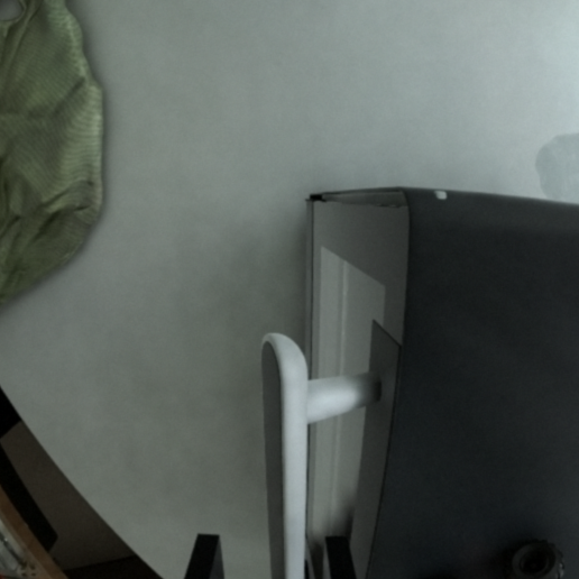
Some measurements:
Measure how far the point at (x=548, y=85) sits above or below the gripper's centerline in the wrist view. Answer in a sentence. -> The up/down offset of the point at (x=548, y=85) from the tool axis, in the gripper frame, is 10.0 in up.
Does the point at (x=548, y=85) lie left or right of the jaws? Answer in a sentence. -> Relative to my fingers, the point at (x=548, y=85) is on my right.
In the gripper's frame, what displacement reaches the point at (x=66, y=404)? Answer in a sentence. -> The hand-frame displacement from the fingertips to the point at (x=66, y=404) is 8.5 in to the left, 1.5 in down and 9.6 in forward.
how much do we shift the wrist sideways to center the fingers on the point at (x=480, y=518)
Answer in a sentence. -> The lateral offset of the point at (x=480, y=518) from the gripper fingertips is 3.1 in to the right.
